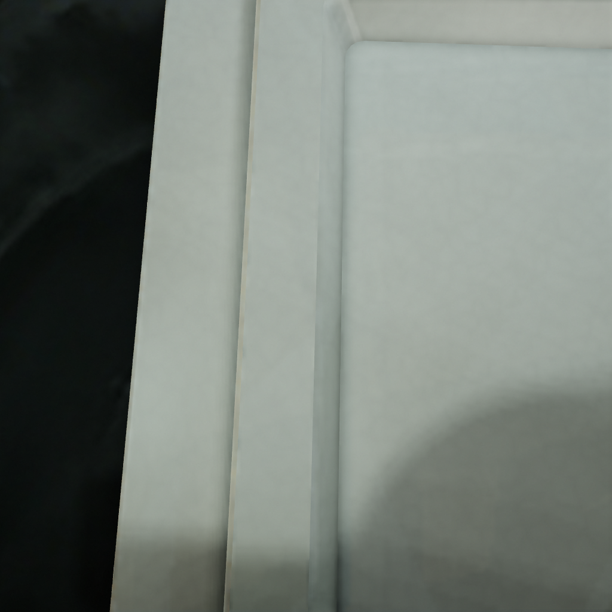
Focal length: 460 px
| depth to the spot at pixel [216, 49] | 9.3 cm |
| estimated depth of the spot at pixel [193, 195] | 8.8 cm |
| the spot at pixel [69, 168] z-depth | 14.3 cm |
